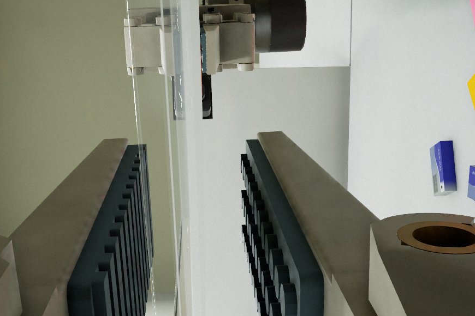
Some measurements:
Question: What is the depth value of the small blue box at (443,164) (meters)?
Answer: 0.617

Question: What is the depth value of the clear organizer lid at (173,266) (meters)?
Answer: 0.090

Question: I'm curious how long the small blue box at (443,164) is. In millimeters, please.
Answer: 56

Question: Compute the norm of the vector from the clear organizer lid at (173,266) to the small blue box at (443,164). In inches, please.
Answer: 23.1

